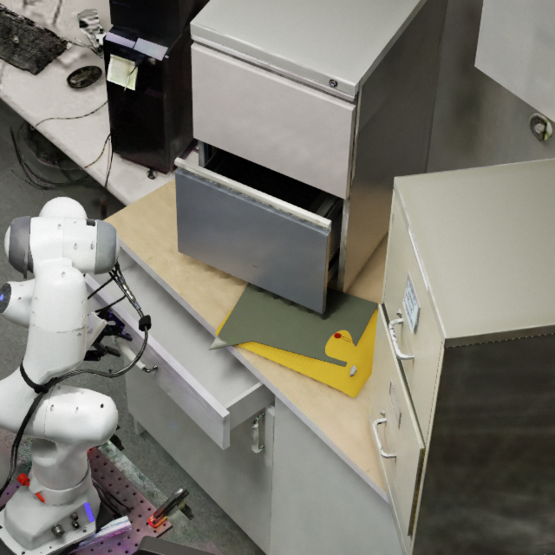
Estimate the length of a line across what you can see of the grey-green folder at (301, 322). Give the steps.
Actual size ≈ 30.6 cm
Endpoints: (230, 313), (364, 330)
Apparent size = √((364 - 230)² + (330 - 313)²) = 135 px
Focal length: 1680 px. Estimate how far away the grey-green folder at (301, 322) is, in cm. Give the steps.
Distance = focal length · actual size / apparent size = 1680 · 30.6 / 135 = 380.8 cm
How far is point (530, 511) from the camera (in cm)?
328.3
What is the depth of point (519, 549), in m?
3.39
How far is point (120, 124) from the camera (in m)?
4.29
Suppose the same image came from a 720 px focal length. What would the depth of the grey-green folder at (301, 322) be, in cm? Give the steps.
Distance = focal length · actual size / apparent size = 720 · 30.6 / 135 = 163.2 cm
